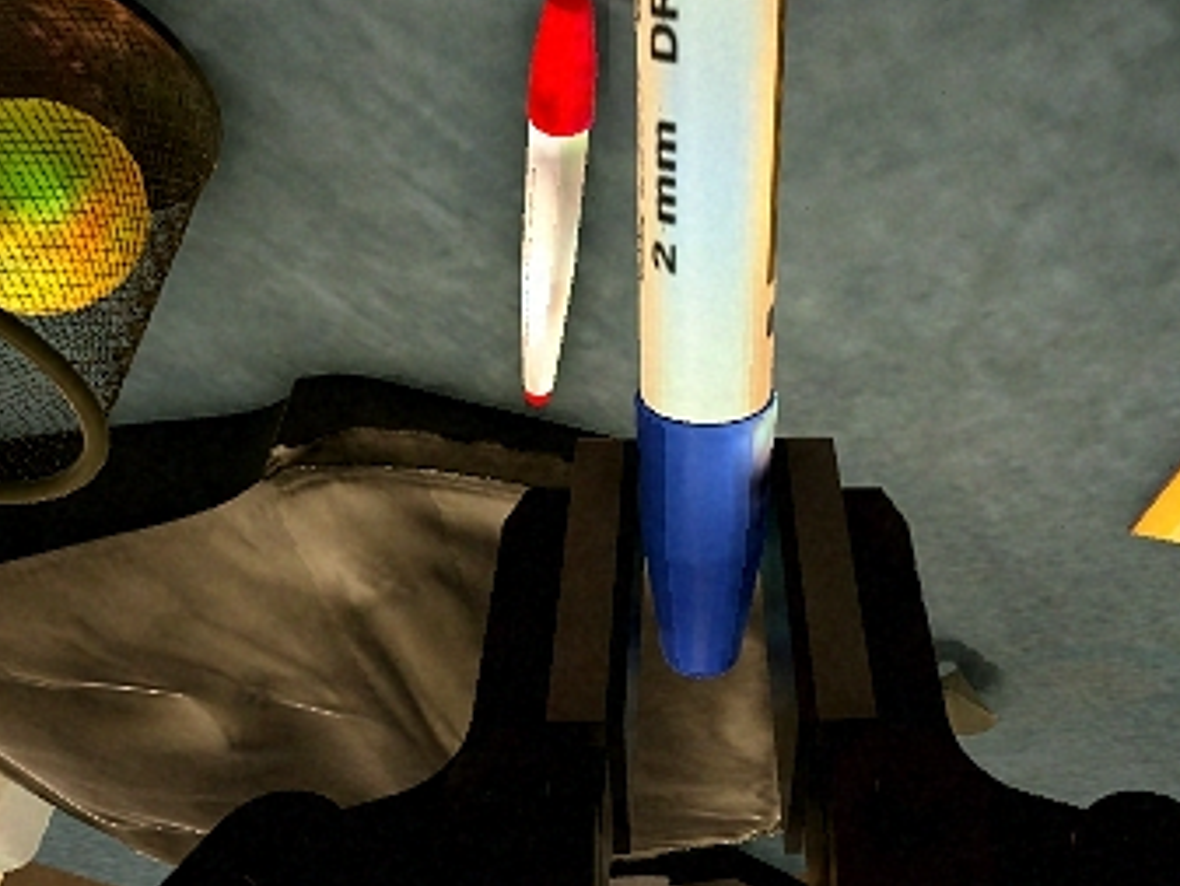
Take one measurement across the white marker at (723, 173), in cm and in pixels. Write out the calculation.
Real span: about 1.3 cm
Endpoints: (638, 173), (779, 173)
Span in pixels = 779 - 638 = 141 px
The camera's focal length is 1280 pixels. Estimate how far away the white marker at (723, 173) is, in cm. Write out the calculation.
Depth = focal length * real span / span in pixels = 1280 * 1.3 / 141 = 11.8 cm
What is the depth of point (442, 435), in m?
0.396
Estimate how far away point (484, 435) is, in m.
0.399
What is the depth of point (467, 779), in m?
0.102
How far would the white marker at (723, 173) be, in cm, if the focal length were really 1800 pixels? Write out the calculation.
Depth = focal length * real span / span in pixels = 1800 * 1.3 / 141 = 16.6 cm
